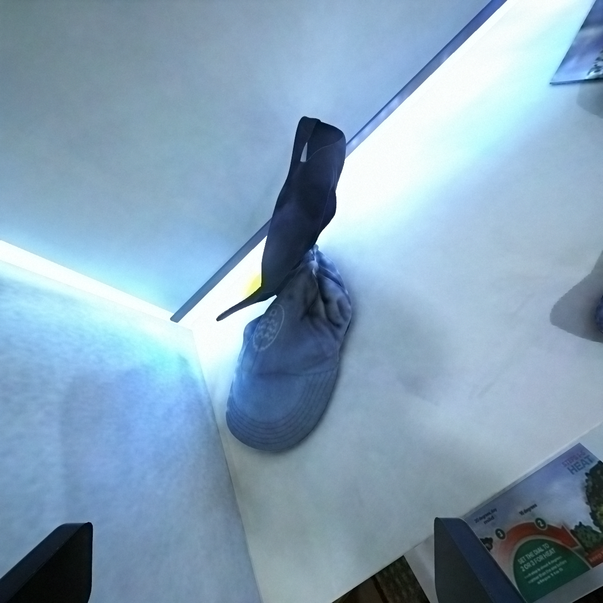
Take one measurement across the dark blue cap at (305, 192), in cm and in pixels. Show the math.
True span ~ 22.9 cm
Opposite edges: (260, 301), (334, 126)
Span in pixels = sqrt((334 - 260)**2 + (301 - 126)**2) = 190 px
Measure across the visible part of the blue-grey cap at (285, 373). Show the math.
True span ~ 25.7 cm
Opposite edges: (266, 451), (317, 244)
Span in pixels = sqrt((317 - 266)**2 + (451 - 244)**2) = 213 px
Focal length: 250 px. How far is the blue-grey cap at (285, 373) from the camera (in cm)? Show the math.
Depth = focal length * true span / span in pixels = 250 * 25.7 / 213 = 30.2 cm
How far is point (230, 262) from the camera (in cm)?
42.3
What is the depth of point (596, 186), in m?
0.239
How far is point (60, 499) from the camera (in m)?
0.191
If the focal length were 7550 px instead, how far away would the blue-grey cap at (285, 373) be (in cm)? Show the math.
Depth = focal length * true span / span in pixels = 7550 * 25.7 / 213 = 911.0 cm
